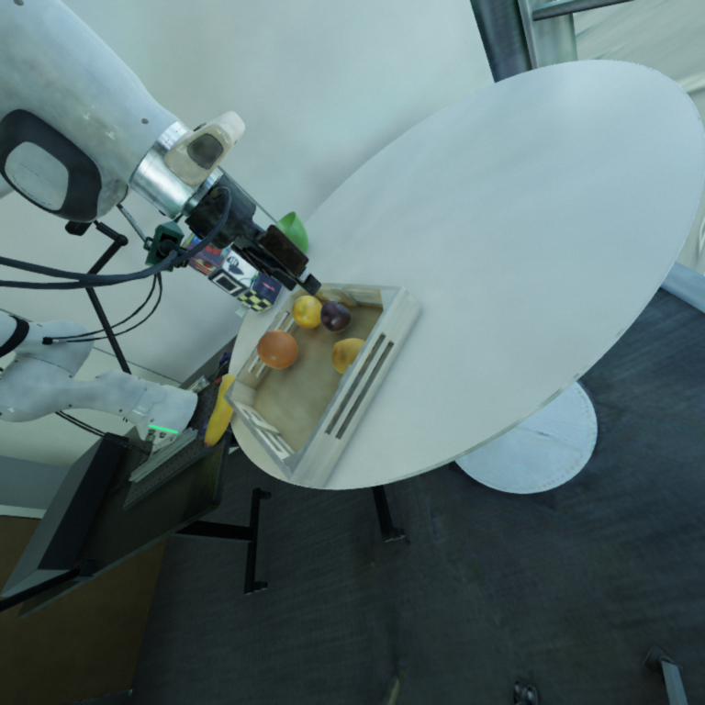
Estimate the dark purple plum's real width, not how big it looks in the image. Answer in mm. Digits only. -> 53
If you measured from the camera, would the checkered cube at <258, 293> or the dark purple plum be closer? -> dark purple plum
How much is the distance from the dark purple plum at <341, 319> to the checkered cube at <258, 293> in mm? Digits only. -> 364
